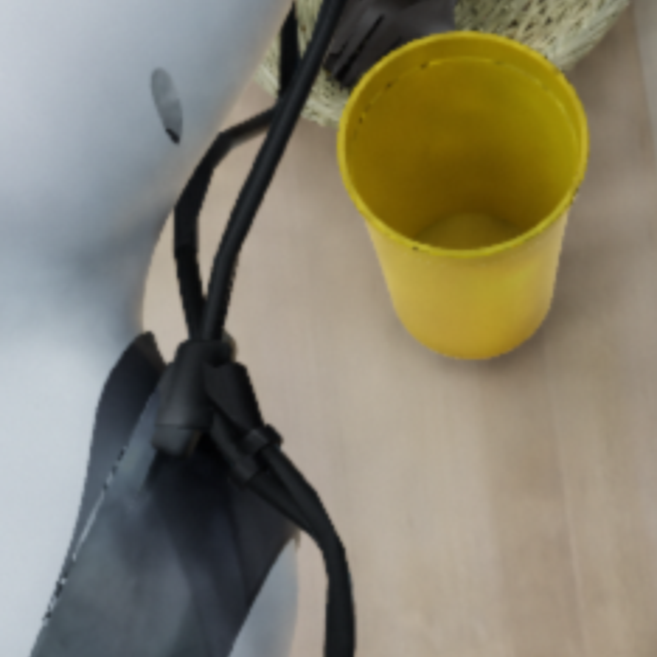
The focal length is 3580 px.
[request] Camera distance of the yellow cup at 478,197? Round it.
[reply] 1.3 metres
[request] what depth is point 108,624 at
Round it.
[reply] 0.8 metres
[request] What depth does the camera see point 607,141 at? Round it.
[reply] 1.4 metres
[request] From where this photo was taken, how far away is point 596,388? Round it.
[reply] 1.3 metres
[request] What's the depth to point 402,520? Round it.
[reply] 1.3 metres
